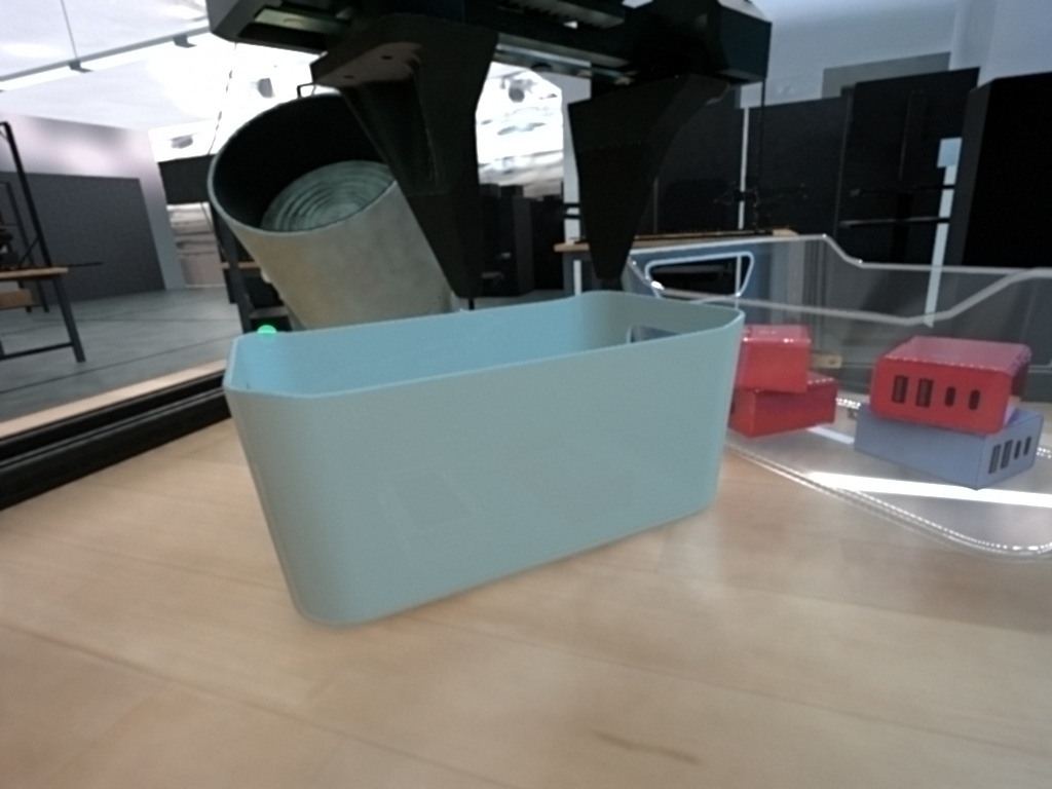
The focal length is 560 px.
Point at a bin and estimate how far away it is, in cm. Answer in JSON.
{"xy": [415, 499], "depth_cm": 18.1}
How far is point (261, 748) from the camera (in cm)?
14.9
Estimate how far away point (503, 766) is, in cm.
13.9
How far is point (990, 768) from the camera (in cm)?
13.2
